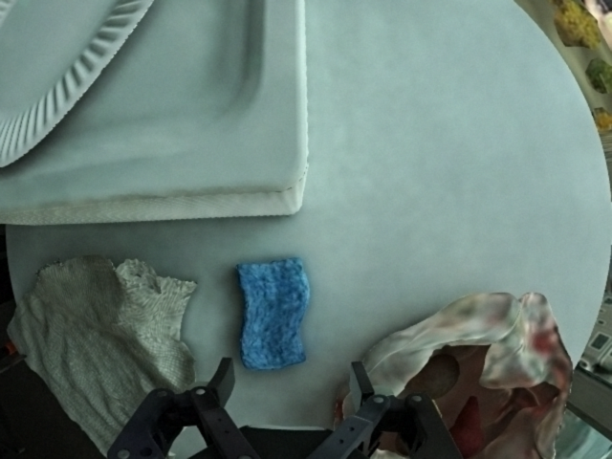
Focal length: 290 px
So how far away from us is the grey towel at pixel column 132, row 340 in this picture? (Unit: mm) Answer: Approx. 239 millimetres
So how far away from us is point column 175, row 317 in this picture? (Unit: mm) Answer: Approx. 269 millimetres
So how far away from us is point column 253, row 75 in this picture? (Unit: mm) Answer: Approx. 111 millimetres
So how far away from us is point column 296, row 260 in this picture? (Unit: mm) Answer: Approx. 265 millimetres
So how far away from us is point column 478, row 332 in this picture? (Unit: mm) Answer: Approx. 197 millimetres
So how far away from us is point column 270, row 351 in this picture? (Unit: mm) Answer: Approx. 264 millimetres
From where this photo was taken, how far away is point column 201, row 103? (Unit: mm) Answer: Approx. 113 millimetres
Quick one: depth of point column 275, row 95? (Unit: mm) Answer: Approx. 110 millimetres
